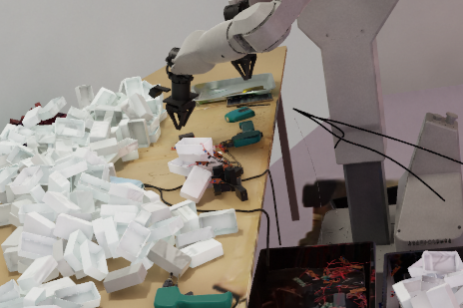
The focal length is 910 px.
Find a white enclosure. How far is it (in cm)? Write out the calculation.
Location: (447, 258)
Edge pixels: (422, 262), (458, 262)
Size in the image = 458 - 422 = 36 px
Physical size ~ 9.7 cm
Distance from the camera = focal length * physical size / size in the image = 910 * 9.7 / 36 = 245.2 cm
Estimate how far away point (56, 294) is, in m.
1.96
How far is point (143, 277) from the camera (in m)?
1.98
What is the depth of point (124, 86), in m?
3.10
